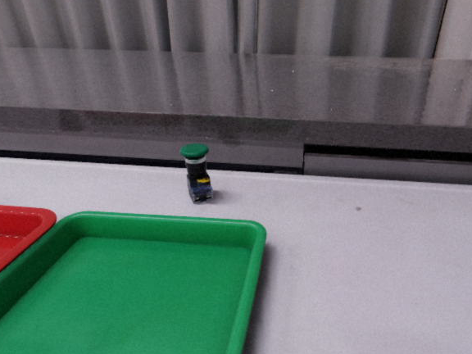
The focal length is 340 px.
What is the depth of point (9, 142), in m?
0.615
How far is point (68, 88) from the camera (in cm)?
66.6
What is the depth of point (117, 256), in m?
0.384
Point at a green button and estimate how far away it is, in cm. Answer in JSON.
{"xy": [197, 161], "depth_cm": 45.8}
